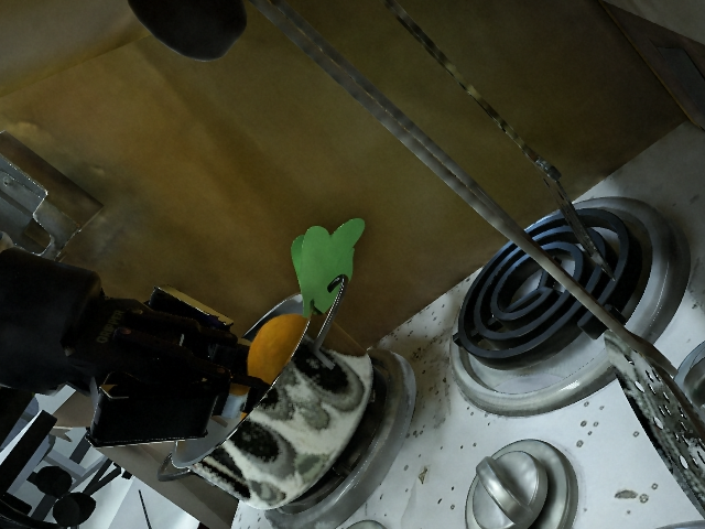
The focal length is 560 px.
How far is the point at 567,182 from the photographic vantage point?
338 millimetres

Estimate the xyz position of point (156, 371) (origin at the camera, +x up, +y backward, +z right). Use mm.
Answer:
(-59, -305, -108)

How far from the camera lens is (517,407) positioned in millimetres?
257

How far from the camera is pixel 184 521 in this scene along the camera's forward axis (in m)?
1.971

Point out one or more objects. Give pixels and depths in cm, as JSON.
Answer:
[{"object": "stove knob", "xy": [503, 484], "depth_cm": 21.1}, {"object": "silver pot", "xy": [300, 405], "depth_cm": 29.2}, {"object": "hanging silver utensil", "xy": [694, 475], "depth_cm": 12.1}]

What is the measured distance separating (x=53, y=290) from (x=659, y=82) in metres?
0.342

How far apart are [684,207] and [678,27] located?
236 millimetres

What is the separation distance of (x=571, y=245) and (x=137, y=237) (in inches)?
11.26

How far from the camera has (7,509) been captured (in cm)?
25.1

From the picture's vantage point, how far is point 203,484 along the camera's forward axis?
1.006 m

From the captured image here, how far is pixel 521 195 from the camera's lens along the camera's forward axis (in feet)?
1.134

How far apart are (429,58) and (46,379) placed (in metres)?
0.267

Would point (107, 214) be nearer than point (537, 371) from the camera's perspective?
No

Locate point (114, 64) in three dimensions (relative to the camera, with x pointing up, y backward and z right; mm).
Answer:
(119, -329, -142)

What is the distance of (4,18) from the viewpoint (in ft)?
0.439

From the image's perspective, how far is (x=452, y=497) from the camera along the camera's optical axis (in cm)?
25.5

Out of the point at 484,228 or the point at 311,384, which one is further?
the point at 484,228

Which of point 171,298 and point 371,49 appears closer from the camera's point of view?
point 371,49
